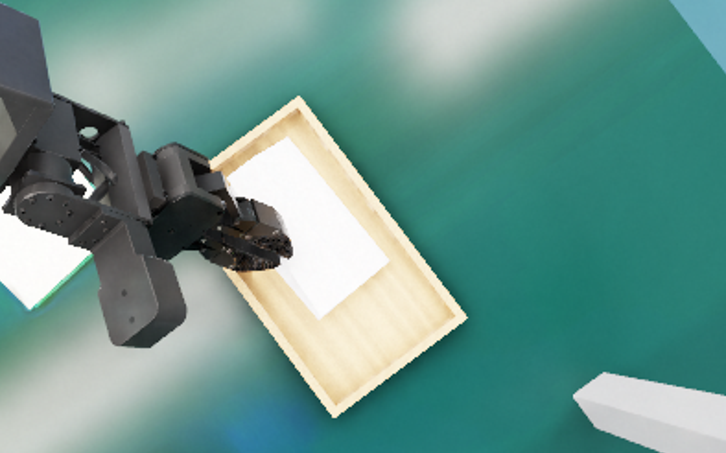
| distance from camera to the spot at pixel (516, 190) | 718 millimeters. |
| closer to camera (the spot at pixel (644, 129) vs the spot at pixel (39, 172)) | The spot at pixel (39, 172). |
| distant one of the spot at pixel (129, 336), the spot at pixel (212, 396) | The spot at pixel (212, 396). |
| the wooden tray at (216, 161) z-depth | 661 millimeters. |
